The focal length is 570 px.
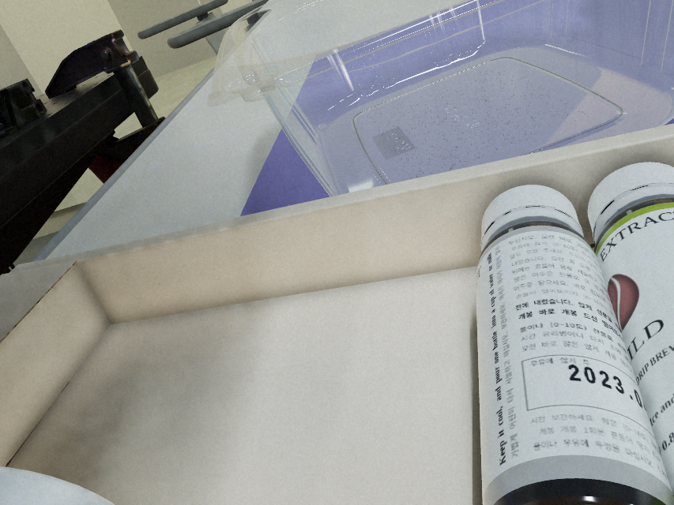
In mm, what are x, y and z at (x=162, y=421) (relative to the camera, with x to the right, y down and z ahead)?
(-43, 41, 138)

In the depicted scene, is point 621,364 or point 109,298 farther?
point 109,298

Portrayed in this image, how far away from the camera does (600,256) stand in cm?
10.8

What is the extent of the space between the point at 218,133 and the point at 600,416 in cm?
31.7

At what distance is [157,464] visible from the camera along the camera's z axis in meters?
0.127

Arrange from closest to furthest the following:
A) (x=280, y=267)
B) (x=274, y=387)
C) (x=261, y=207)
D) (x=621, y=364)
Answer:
(x=621, y=364)
(x=274, y=387)
(x=280, y=267)
(x=261, y=207)

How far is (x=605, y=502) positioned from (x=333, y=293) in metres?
0.100

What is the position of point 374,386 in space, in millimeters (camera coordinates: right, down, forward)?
(8, 29, 124)

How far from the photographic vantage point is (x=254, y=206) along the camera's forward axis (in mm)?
232

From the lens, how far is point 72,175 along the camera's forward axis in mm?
527

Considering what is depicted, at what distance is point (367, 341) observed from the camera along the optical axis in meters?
0.137

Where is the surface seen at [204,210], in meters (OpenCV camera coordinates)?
(-0.060, -0.019, 0.256)

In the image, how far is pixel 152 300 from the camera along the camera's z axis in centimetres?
17.8

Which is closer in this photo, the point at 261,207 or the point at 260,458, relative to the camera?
the point at 260,458

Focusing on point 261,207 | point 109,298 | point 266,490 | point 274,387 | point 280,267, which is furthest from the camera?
point 261,207

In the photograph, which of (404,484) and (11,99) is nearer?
(404,484)

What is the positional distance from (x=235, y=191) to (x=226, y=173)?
0.030m

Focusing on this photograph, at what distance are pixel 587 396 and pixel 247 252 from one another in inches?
4.09

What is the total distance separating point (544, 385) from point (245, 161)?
0.773 feet

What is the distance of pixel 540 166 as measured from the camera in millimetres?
128

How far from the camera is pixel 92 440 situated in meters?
0.142

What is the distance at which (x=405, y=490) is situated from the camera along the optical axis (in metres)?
0.101
